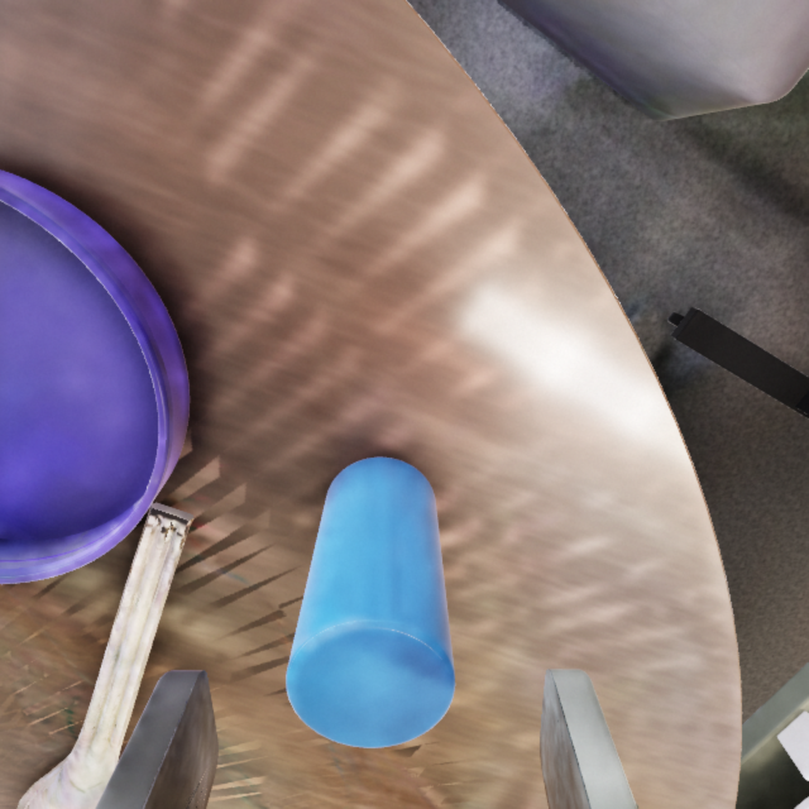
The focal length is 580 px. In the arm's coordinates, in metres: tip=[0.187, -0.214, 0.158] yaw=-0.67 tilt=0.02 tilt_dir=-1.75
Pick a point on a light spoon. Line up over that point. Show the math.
Light spoon: at (101, 756)
Where the gripper would land: (386, 509)
Gap right in the picture ≈ -0.091 m
Gap up in the picture ≈ -0.086 m
Picture right, in the arm's axes = (cos(yaw), sin(yaw)) = (cos(-0.67), sin(-0.67)) = (0.784, -0.621)
Picture up, in the arm's axes = (-sin(yaw), cos(yaw)) = (0.621, 0.784)
Move = gap right × picture right + gap up × picture up = -0.091 × (0.784, -0.621) + (-0.086) × (0.621, 0.784) = (-0.125, -0.011) m
Goal = tip + move = (0.187, -0.214) + (-0.125, -0.011) = (0.062, -0.225) m
Length of the move = √((-0.125)² + (-0.011)²) = 0.125 m
Lined up before the move (within 0.02 m)? 0.125 ≥ 0.02, so no
